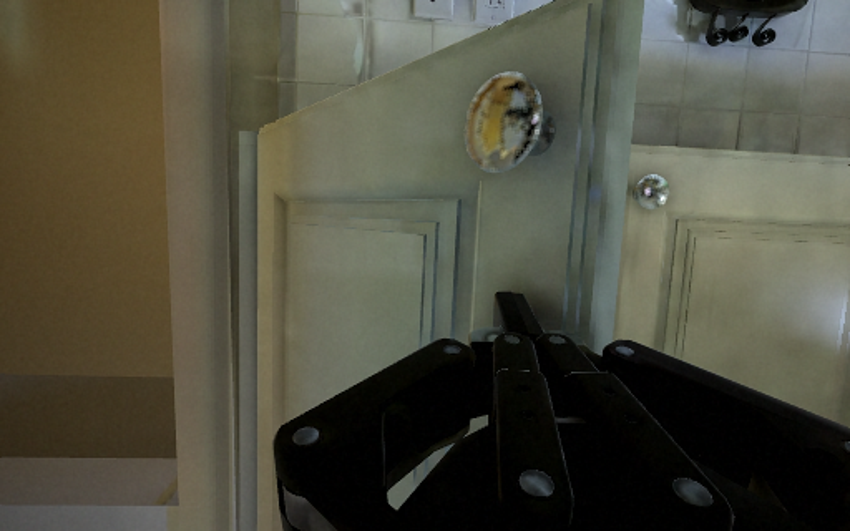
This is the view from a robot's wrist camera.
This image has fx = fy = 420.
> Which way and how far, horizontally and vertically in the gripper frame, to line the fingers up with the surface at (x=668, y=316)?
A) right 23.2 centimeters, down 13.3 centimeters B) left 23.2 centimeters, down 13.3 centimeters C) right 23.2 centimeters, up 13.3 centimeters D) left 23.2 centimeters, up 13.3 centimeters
A
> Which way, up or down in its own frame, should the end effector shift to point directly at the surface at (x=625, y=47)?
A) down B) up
B
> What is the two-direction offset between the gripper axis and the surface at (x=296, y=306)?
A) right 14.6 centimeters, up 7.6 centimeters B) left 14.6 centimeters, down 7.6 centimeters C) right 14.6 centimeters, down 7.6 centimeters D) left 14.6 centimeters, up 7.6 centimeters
B
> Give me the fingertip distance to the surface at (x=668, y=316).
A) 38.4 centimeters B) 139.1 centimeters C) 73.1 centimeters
A
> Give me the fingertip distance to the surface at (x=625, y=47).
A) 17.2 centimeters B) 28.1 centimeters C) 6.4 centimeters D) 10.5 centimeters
D
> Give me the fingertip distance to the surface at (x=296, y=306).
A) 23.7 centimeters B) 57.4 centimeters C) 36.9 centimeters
A
